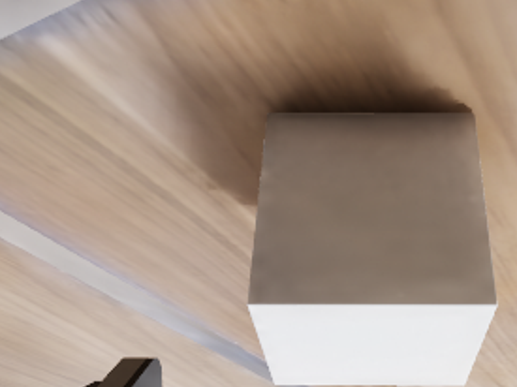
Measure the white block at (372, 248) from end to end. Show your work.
Real size ~ 8.8 cm
Edges: (372, 112), (372, 385)
Size in pixels = 385 - 112 = 273 px
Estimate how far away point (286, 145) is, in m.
0.199
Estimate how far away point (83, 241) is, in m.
0.276
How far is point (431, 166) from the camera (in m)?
0.195
